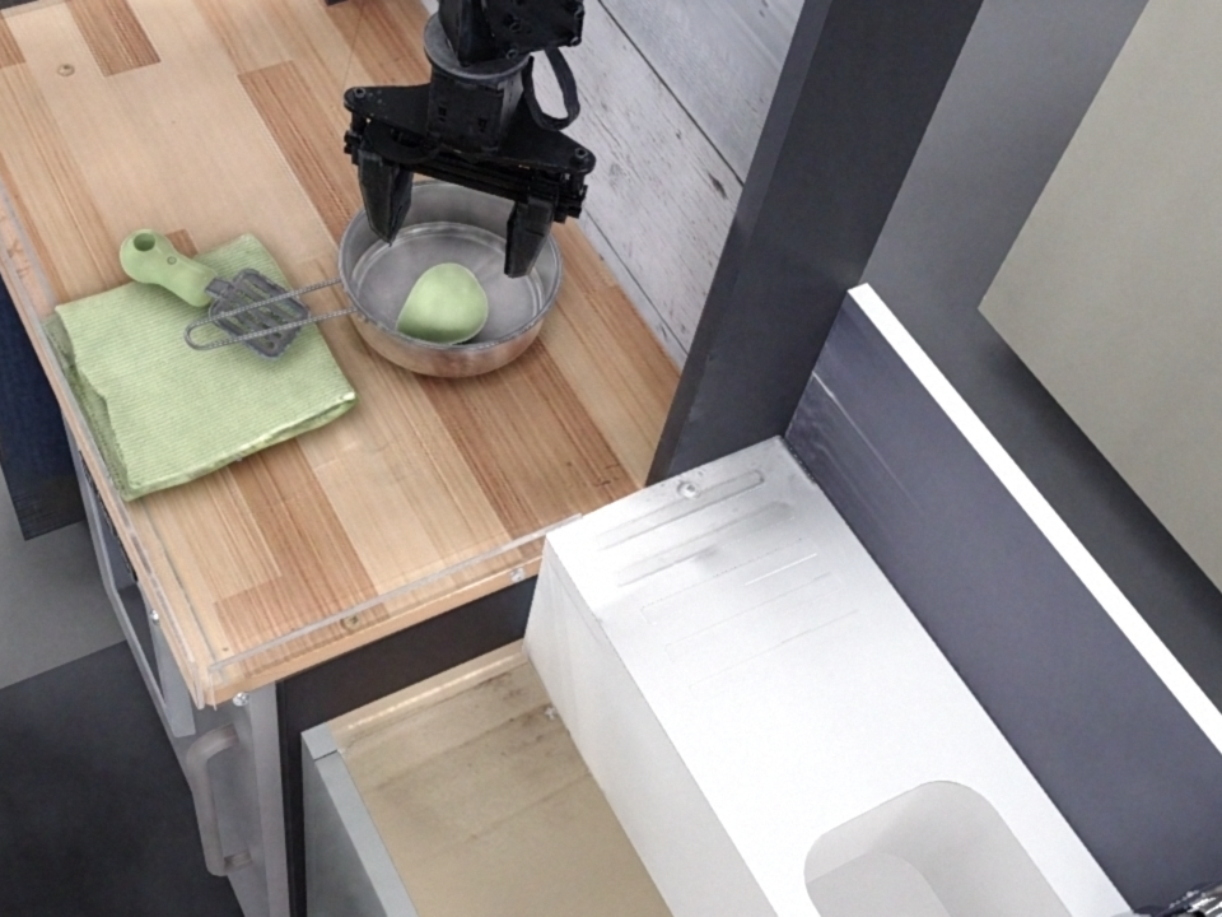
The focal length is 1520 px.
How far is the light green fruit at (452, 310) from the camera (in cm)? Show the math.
Actual size ~ 3.4 cm
Opposite edges: (412, 290), (483, 325)
Size in the image = sqrt((483 - 412)**2 + (325 - 290)**2) = 79 px
Depth = focal length * actual size / size in the image = 1520 * 3.4 / 79 = 65.4 cm
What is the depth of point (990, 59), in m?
1.617
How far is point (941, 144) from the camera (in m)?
1.539
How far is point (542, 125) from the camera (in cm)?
56.8
